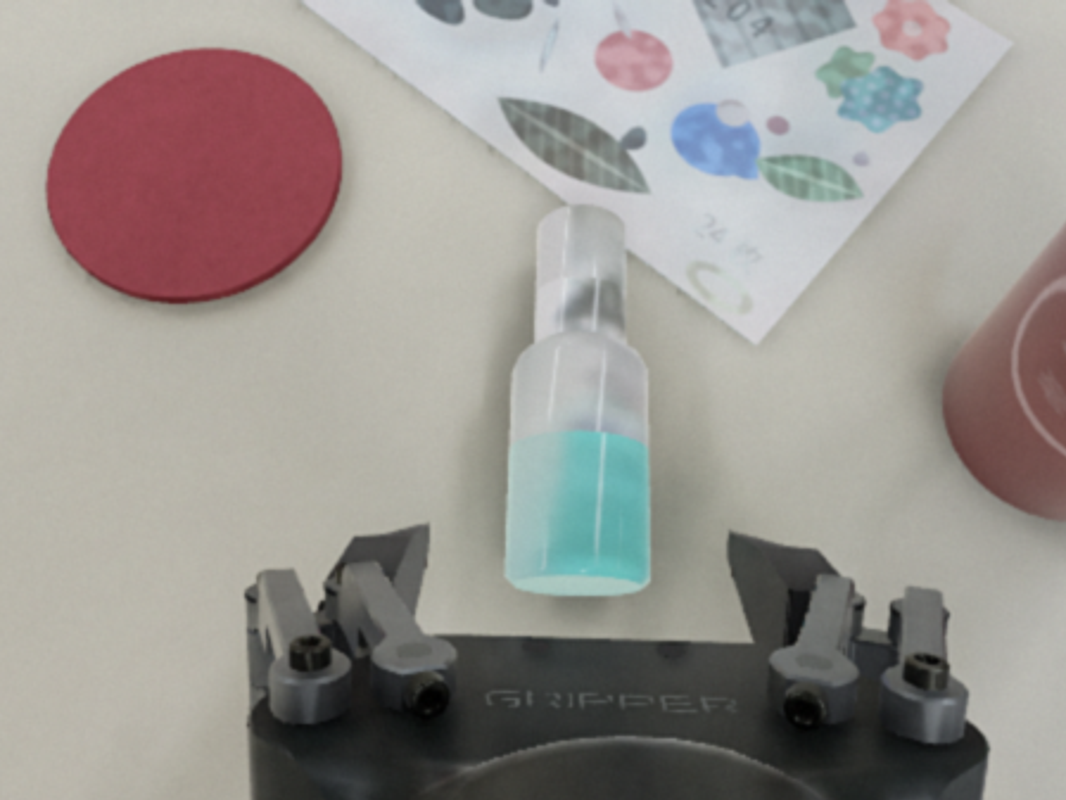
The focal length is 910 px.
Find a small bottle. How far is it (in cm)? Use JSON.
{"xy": [589, 547], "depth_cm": 21.3}
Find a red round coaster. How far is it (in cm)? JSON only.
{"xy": [167, 198], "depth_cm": 28.2}
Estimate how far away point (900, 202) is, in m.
0.28
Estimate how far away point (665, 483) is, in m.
0.26
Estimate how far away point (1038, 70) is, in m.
0.30
